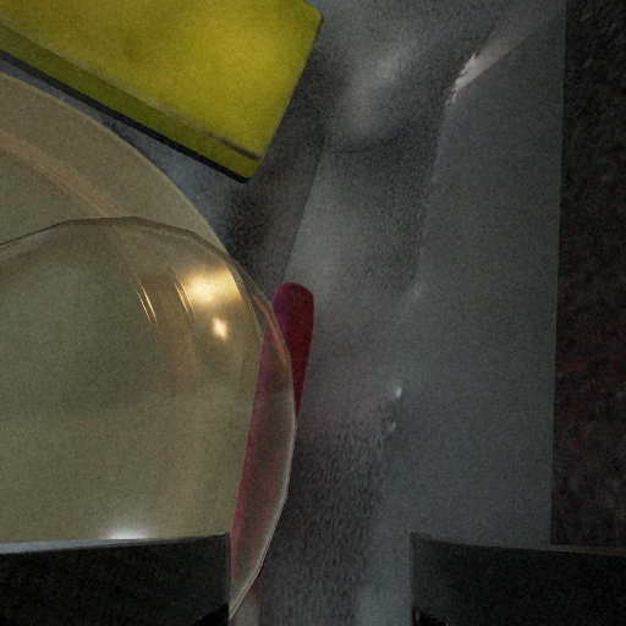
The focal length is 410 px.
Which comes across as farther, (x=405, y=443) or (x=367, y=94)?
(x=367, y=94)

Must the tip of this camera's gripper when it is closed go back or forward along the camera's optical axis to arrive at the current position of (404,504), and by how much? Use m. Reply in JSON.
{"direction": "forward", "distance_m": 0.039}

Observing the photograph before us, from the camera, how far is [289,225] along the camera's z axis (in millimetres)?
182

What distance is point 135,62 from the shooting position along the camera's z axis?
0.14 metres

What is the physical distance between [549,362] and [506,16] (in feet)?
0.47

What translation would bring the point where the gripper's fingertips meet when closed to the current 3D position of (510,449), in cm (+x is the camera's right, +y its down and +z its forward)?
(4.3, -1.4, 2.2)

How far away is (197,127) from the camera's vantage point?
148 mm

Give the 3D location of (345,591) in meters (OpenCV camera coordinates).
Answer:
(0.009, 0.077, 0.113)

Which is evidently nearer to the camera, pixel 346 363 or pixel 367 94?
pixel 346 363

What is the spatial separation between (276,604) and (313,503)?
0.104 feet

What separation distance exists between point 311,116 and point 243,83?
51mm

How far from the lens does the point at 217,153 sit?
15.8 centimetres

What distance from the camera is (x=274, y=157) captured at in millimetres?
187

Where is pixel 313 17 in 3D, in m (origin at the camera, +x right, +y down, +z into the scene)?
(0.000, -0.129, 0.179)

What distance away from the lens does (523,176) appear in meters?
0.12

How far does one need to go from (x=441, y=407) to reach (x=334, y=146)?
0.14m

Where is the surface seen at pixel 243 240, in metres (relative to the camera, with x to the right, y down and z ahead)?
(-0.029, -0.030, 0.171)

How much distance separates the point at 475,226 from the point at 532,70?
59mm

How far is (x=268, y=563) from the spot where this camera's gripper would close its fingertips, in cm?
7.9

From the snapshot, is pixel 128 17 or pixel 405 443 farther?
pixel 128 17

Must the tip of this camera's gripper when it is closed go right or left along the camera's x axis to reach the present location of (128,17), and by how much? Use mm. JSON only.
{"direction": "left", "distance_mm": 64}

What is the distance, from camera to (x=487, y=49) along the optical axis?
0.16 meters

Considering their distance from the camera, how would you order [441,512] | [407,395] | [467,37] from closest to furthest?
[441,512]
[407,395]
[467,37]

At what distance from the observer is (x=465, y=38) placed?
17.2cm

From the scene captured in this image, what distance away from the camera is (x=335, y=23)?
19.8 cm

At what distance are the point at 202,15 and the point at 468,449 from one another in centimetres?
17.5

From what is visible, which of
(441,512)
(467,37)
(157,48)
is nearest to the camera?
(441,512)
